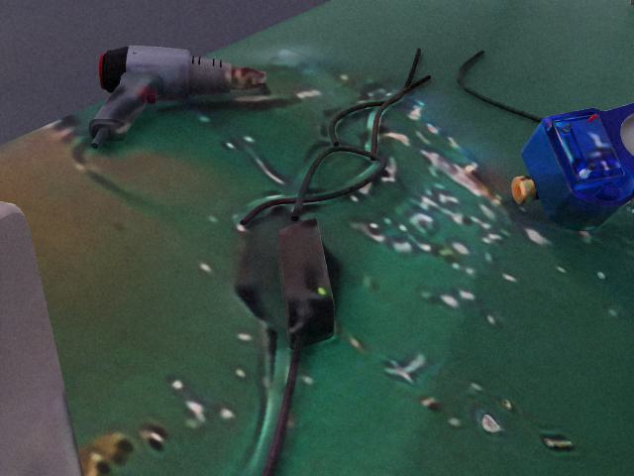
From where this photo was taken, how far away is the blue water meter located at (592, 180) in inches?
24.0 inches.

distance camera the black power adapter located at (307, 293)
In inches, please.
20.3 inches.

How much more distant than the black cord located at (279, 424) is pixel (110, 111) in inches?
17.6 inches.

Going by depth from the camera, is pixel (301, 248) the nearer one relative to pixel (518, 182)? Reply YES or NO.
YES.

What's the camera depth reading for pixel (317, 296) in inches?
20.1 inches.

What's the camera depth reading for pixel (155, 64) in inches?
38.0 inches.

